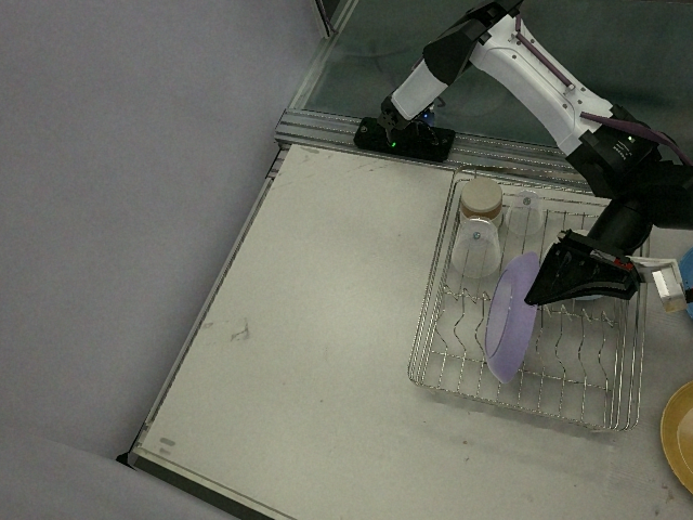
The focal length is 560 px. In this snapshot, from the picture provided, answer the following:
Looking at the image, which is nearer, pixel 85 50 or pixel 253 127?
pixel 85 50

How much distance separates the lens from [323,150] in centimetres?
119.8

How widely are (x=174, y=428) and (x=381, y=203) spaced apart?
565mm

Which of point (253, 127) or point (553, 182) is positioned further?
point (253, 127)

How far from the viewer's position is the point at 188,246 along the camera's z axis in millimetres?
1041

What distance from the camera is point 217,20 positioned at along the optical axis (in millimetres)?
990

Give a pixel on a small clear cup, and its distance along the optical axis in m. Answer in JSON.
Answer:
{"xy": [527, 206], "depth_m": 0.929}

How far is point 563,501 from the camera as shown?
2.634 ft

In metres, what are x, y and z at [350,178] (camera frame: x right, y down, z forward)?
(0.007, -0.167, 1.148)

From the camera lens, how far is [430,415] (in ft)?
2.928

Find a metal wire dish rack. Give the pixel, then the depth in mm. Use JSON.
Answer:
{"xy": [462, 167], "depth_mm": 976}

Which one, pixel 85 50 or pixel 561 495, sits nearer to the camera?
pixel 85 50

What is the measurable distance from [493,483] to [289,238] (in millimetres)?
565

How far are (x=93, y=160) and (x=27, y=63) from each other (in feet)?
0.526

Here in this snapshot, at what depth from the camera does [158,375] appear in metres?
1.021

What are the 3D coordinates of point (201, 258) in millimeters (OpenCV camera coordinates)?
(-283, -3, 1081)

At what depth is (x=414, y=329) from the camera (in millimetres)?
966

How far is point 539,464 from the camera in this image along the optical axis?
0.831m

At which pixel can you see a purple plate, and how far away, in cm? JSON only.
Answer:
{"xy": [509, 301], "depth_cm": 77.8}

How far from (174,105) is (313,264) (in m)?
0.377
